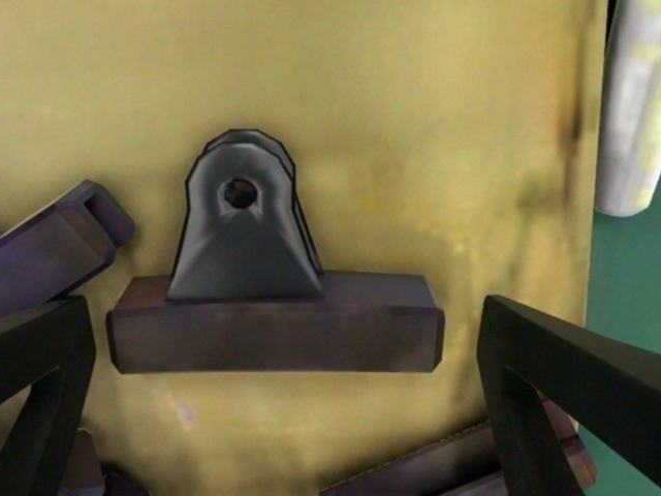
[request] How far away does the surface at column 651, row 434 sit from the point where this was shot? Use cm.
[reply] 6.4
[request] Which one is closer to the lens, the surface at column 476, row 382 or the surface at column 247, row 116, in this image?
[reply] surface at column 247, row 116
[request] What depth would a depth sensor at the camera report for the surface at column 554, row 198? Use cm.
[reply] 12.0
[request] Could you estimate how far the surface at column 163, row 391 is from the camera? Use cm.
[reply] 13.8
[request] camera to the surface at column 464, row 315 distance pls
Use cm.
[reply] 13.1
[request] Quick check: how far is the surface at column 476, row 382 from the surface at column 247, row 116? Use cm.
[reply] 7.8
